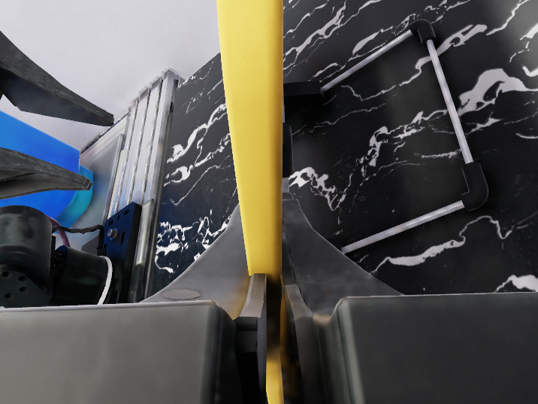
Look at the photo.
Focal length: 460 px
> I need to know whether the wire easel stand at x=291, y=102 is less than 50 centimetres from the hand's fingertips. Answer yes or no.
yes
